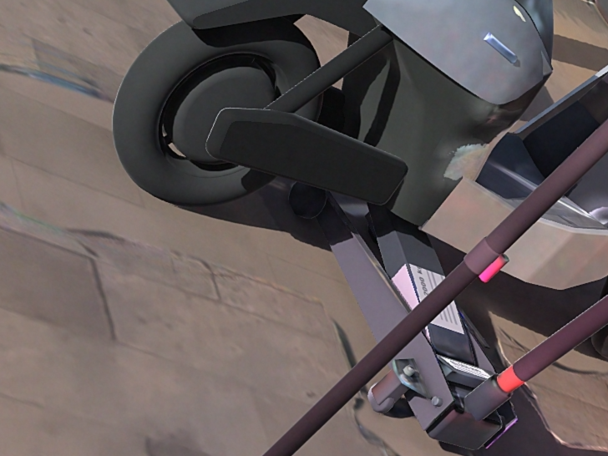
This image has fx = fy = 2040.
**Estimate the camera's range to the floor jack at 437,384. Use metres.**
3.8 metres

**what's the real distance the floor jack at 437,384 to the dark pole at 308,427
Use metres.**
0.7 metres

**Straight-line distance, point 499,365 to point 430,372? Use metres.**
0.5 metres

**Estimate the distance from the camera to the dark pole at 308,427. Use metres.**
3.2 metres

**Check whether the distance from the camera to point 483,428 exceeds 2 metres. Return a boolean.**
true

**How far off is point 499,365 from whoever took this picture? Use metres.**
4.3 metres

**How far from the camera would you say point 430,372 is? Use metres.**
3.9 metres

